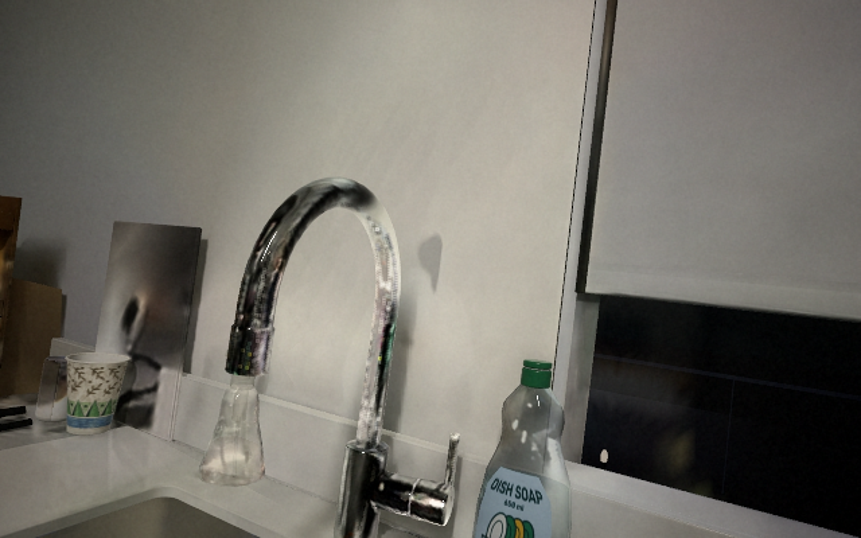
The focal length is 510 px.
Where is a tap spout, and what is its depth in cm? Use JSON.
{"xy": [311, 197], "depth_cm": 40.4}
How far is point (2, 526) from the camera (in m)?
0.507
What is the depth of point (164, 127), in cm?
91.0
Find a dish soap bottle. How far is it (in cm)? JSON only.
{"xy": [533, 451], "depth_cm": 48.5}
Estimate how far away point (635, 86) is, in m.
0.598
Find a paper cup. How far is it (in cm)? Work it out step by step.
Location: (98, 402)
Edge pixels: (97, 352), (100, 432)
Apparent size = √((100 − 97)² + (432 − 352)²) = 80 px
Physical size ≈ 13.3 cm
Distance = focal length × physical size / apparent size = 510 × 13.3 / 80 = 84.8 cm
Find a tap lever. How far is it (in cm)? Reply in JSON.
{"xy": [433, 501], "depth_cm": 52.1}
